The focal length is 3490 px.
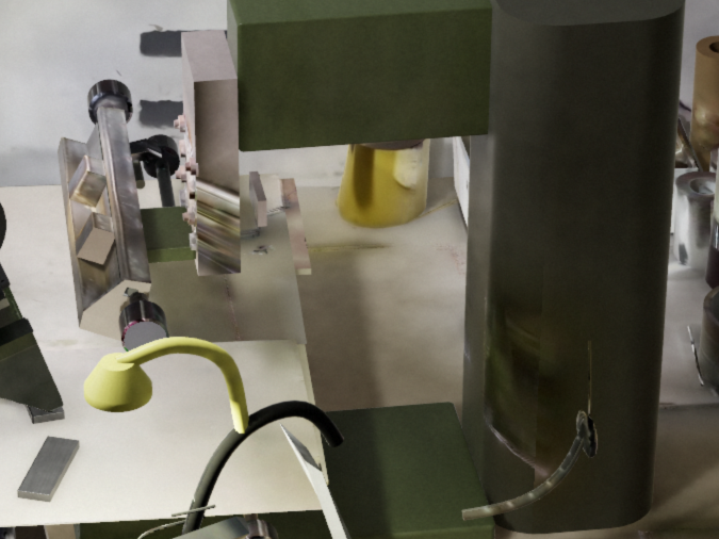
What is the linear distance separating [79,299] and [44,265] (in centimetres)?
28.8

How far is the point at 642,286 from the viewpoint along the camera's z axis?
8.089ft

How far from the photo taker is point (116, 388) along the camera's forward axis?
6.596 feet

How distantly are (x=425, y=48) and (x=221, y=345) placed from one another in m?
0.297

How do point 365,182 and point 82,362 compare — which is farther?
point 365,182

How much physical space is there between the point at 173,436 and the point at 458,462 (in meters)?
0.250

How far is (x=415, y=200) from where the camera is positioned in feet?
9.669

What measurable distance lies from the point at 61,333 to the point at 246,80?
0.290 metres

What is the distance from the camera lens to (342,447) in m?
2.608

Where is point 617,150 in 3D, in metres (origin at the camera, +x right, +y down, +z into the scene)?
(0.177, -0.081, 2.403)

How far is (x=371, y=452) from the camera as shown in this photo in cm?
260.3

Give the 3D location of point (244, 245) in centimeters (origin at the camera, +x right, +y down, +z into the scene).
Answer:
(-8.9, -1.8, 268.3)

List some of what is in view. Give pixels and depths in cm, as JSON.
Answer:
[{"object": "long metal fixture", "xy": [100, 259], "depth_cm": 241.5}]

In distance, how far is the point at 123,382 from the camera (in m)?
2.011

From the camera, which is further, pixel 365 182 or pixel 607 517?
pixel 365 182

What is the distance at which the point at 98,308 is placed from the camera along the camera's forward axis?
234.8 cm

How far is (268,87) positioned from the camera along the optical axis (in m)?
2.396

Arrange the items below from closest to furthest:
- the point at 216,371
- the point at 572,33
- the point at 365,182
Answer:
the point at 572,33
the point at 216,371
the point at 365,182
